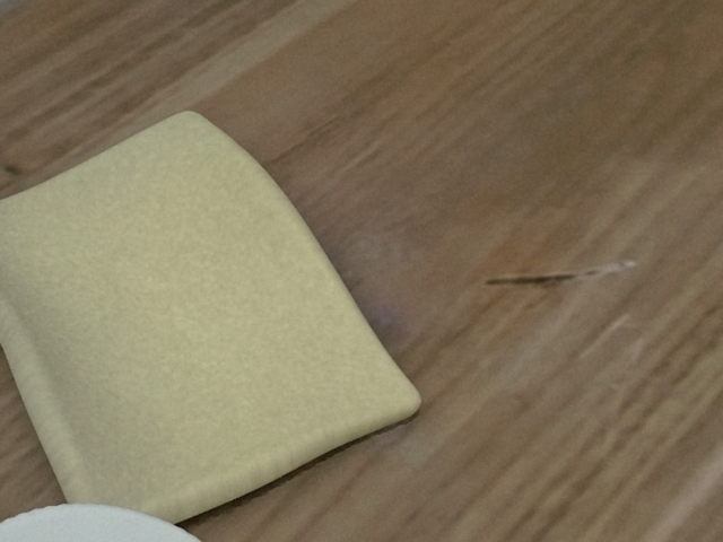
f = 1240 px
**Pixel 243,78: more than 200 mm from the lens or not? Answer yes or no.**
yes

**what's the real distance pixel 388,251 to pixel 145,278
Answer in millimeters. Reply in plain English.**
61 mm

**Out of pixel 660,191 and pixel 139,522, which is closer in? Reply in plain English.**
That's pixel 139,522.

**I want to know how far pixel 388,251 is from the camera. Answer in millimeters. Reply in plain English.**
312 mm or so.

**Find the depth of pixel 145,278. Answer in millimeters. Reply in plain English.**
293 mm.

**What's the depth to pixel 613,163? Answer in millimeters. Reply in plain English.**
334 mm, roughly.

